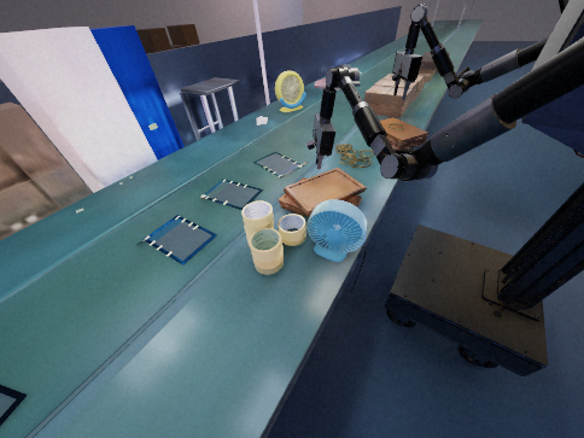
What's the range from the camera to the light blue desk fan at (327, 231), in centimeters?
63.2

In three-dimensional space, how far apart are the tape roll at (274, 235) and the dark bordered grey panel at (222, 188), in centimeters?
46.8

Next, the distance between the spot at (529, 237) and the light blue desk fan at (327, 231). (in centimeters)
189.7

